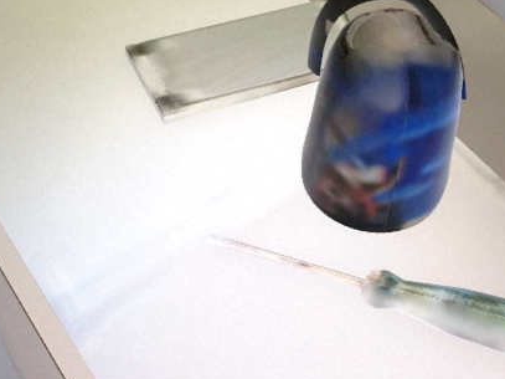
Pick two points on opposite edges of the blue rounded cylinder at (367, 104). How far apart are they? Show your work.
Physical size ≈ 8.7 cm
Endpoints: (314, 101), (460, 110)
Size in the image = √((460 - 314)² + (110 - 101)²) = 146 px
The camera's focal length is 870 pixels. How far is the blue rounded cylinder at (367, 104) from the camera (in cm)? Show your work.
Distance from the camera = focal length · physical size / size in the image = 870 · 8.7 / 146 = 51.8 cm
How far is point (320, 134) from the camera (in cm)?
53.6
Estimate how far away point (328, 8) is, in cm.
49.8
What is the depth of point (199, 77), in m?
0.636
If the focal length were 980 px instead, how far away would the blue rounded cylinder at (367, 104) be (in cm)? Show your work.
Distance from the camera = focal length · physical size / size in the image = 980 · 8.7 / 146 = 58.4 cm
